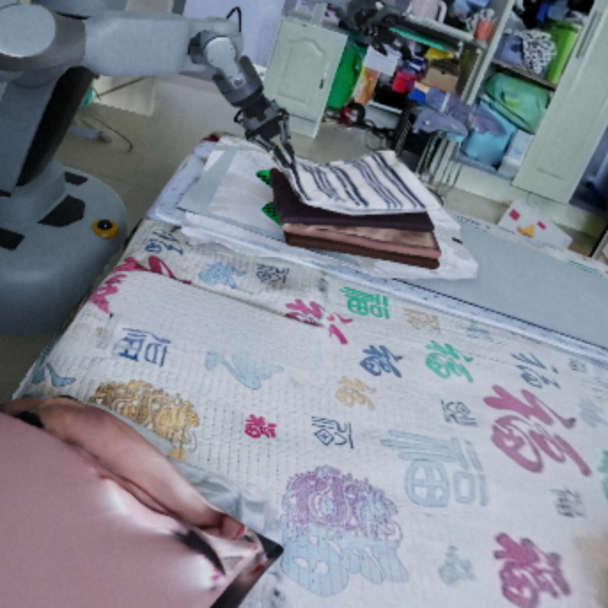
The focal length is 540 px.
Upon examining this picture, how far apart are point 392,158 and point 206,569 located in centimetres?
102.3

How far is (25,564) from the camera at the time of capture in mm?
365

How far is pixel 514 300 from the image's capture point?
114.4 cm

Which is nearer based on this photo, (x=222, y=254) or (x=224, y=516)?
(x=224, y=516)

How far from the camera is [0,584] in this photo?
0.342 m

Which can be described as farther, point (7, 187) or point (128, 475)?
point (7, 187)

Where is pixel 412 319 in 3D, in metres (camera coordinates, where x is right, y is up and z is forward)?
(0.201, -0.030, 0.986)

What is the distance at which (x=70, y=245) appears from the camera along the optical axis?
115.5 centimetres

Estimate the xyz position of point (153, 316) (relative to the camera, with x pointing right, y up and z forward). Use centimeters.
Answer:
(-23.4, -2.0, 81.3)

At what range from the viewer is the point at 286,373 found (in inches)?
31.39

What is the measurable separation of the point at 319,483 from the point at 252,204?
66.9cm

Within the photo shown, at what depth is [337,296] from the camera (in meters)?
0.985

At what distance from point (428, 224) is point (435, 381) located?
366mm

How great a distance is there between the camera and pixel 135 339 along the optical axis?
2.513 feet

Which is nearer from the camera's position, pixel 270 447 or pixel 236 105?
pixel 270 447

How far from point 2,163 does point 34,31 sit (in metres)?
0.572

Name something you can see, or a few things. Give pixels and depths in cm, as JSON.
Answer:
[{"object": "white crumpled sheet", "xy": [451, 238], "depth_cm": 129.2}, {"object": "brown folded garment", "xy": [419, 254], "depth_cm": 106.8}, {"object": "white dotted mat", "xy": [506, 319], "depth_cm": 107.4}, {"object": "grey board", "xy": [605, 307], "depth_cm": 127.0}]

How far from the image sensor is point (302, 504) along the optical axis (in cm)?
62.1
